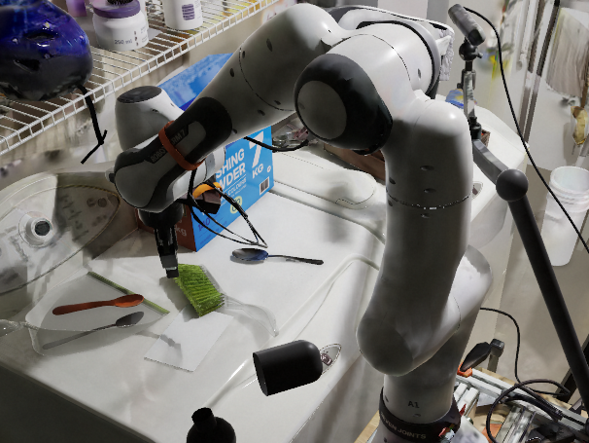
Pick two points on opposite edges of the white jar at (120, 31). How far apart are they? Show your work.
True size ≈ 9.9 cm
Edges: (95, 32), (146, 30)
Size in the image = sqrt((146 - 95)^2 + (32 - 30)^2) = 51 px
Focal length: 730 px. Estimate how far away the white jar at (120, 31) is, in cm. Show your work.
Distance = focal length * true size / size in the image = 730 * 9.9 / 51 = 141.7 cm
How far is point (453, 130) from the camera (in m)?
0.846
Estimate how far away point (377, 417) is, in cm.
137.7
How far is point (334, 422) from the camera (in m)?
1.449
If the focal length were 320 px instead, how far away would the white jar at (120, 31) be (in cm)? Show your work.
Distance = focal length * true size / size in the image = 320 * 9.9 / 51 = 62.1 cm
